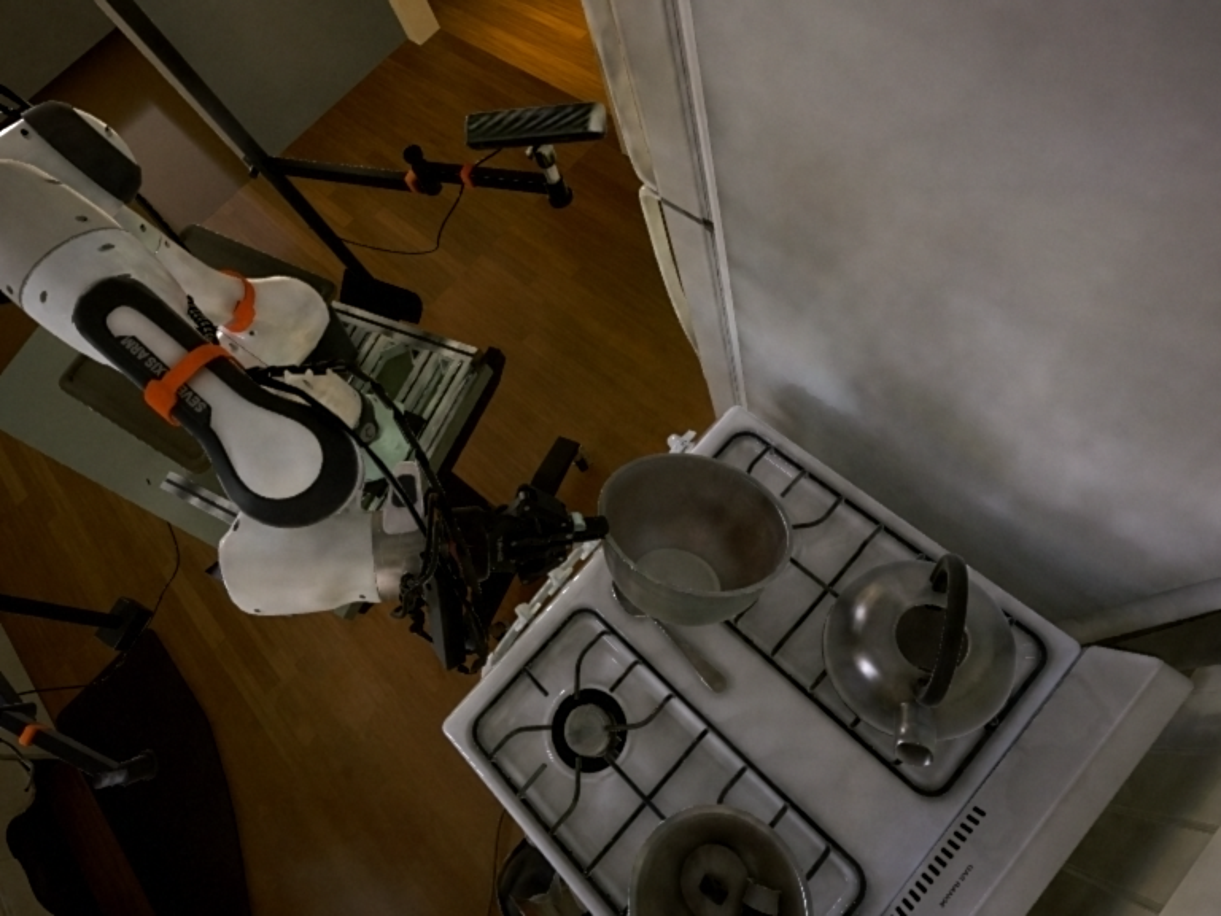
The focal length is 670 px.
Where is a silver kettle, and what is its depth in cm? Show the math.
Position in the image: (900, 679)
Edges: (846, 706), (991, 597)
Span in the image = sqrt((991 - 846)^2 + (706 - 597)^2) = 181 px
Actual span ≈ 18.7 cm
Distance from the camera = focal length * actual span / span in the image = 670 * 18.7 / 181 = 69.2 cm
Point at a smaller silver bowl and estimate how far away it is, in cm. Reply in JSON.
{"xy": [662, 877], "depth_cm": 72.7}
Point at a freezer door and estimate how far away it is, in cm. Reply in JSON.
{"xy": [663, 86], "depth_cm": 64.6}
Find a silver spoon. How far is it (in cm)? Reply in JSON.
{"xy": [708, 676], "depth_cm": 83.6}
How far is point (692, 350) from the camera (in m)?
2.092
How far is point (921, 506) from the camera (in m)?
1.030
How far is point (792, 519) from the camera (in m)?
0.911
